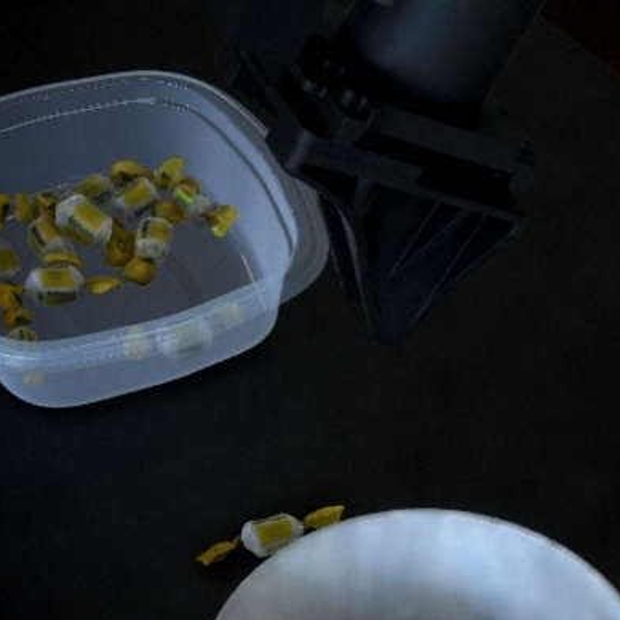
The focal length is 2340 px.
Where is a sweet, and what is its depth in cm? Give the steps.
Position in the image: (275, 534)
Edge pixels: (204, 551), (340, 519)
Size in pixels = sqrt((340 - 204)^2 + (551 - 519)^2) = 140 px
Physical size ≈ 5.7 cm
Distance = focal length * physical size / size in pixels = 2340 * 5.7 / 140 = 95.3 cm
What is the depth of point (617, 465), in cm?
99.8
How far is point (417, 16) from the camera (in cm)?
77.6
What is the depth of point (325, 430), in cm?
99.9
